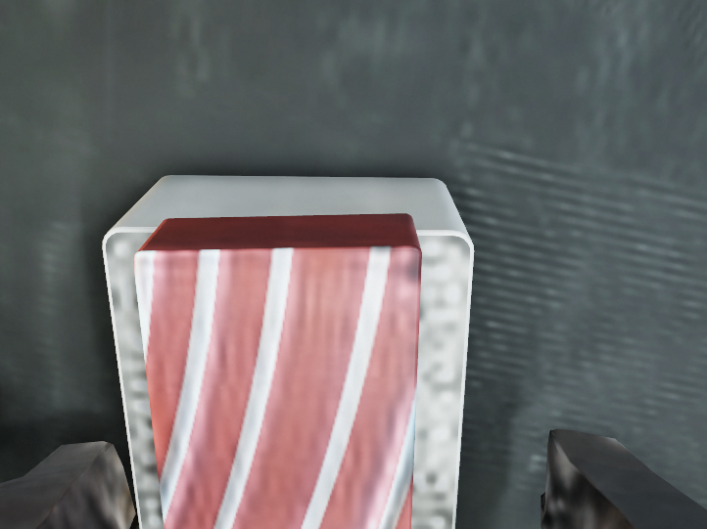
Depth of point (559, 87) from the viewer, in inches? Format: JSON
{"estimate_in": 3.4}

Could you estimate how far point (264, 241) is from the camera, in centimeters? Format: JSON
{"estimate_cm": 6.2}

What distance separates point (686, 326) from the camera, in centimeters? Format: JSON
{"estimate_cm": 9.8}

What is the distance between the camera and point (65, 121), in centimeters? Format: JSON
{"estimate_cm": 8.8}

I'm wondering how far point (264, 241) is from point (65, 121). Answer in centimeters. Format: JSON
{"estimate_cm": 4.1}

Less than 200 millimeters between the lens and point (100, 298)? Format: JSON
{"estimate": true}

